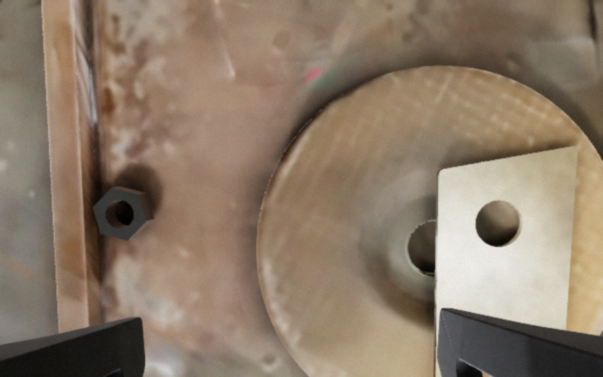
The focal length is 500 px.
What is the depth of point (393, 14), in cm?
20.2
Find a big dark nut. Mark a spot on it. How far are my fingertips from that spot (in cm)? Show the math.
Where the fingertips would meet: at (289, 338), depth ≈ 12.5 cm
Big dark nut: at (106, 228), depth ≈ 19.7 cm
Ahead = object depth - fingertip depth = 19.7 - 12.5 = 7.2 cm
Right of the fingertips ≈ -7.4 cm
Down from the fingertips ≈ -2.2 cm
Total distance = √(ahead² + right² + down²) = √(7.2² + (-7.4)² + (-2.2)²) = 10.6 cm
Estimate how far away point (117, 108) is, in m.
0.206
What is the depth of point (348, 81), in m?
0.204
